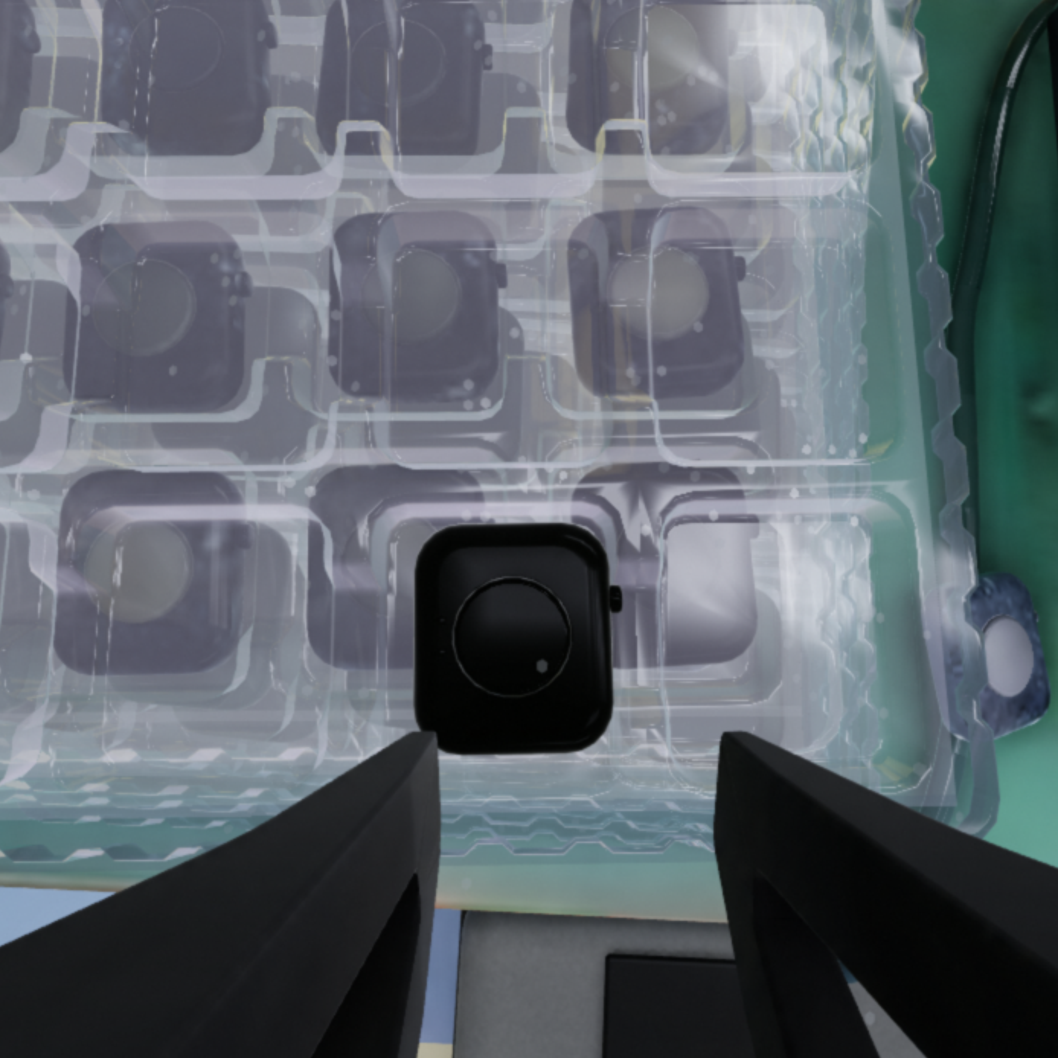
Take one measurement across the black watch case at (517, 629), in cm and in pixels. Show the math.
True size ≈ 4.4 cm
Edge pixels: (517, 522), (517, 754)
Size in the image = 754 - 522 = 232 px
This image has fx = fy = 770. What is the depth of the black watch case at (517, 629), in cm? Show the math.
Depth = focal length · true size / size in the image = 770 · 4.4 / 232 = 14.6 cm
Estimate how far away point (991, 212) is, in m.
0.250
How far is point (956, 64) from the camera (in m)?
0.267
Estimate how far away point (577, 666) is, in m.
0.147
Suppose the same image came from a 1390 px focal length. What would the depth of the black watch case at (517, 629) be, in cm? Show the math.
Depth = focal length · true size / size in the image = 1390 · 4.4 / 232 = 26.4 cm
